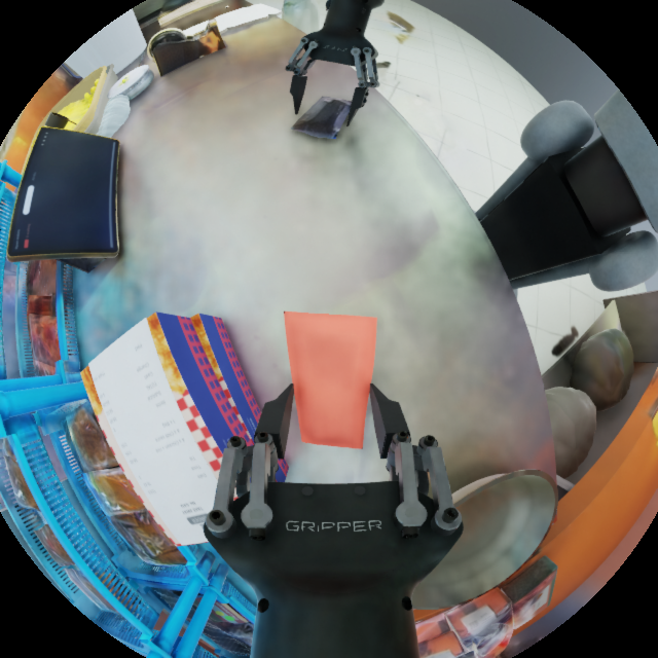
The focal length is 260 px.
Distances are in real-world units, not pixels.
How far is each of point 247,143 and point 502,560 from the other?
2.340 ft

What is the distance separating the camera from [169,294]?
262 mm

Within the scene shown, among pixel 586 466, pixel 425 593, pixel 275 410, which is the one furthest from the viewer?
pixel 586 466

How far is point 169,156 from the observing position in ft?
0.889

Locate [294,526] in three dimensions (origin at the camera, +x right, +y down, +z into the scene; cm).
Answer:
(-1.2, 6.8, 7.0)

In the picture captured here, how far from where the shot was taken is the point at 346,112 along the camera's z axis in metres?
0.272

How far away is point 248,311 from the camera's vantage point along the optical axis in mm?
262

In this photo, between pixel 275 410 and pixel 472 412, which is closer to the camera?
pixel 275 410

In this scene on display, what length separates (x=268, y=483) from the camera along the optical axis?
88 mm

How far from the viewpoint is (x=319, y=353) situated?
171 millimetres

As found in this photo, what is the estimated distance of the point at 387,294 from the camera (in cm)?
26.4

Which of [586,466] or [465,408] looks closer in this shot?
[465,408]

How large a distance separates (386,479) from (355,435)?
0.129m

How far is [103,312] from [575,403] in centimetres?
144.8

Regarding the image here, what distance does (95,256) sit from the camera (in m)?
0.230

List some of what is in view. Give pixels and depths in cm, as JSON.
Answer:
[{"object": "blue plastic rack", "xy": [57, 401], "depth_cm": 14.7}, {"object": "black tablet", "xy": [70, 190], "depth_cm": 19.1}, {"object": "snack box", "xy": [166, 455], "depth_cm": 15.0}]

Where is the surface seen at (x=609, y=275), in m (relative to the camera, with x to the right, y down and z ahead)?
(0.380, -0.073, 0.197)

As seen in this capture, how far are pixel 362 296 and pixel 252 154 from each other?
0.232 meters
